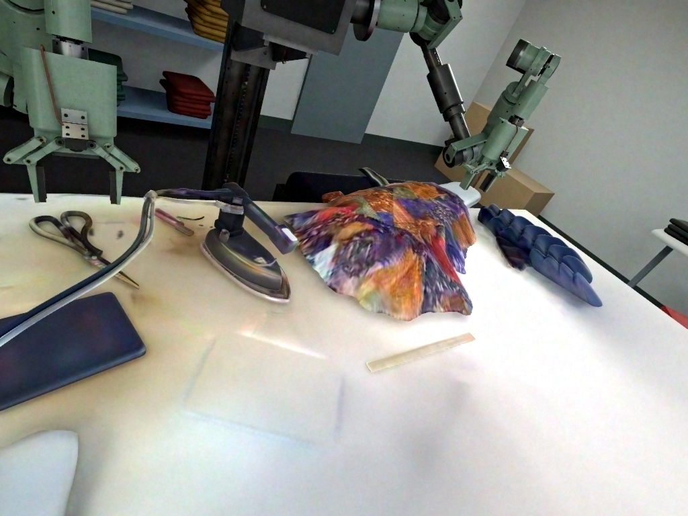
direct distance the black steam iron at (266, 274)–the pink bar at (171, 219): 25cm
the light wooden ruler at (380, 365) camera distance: 66cm
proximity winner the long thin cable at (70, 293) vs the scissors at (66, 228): the long thin cable
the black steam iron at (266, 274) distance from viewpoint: 68cm
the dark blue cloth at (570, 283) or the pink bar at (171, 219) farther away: the dark blue cloth
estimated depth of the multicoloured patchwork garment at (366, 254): 80cm
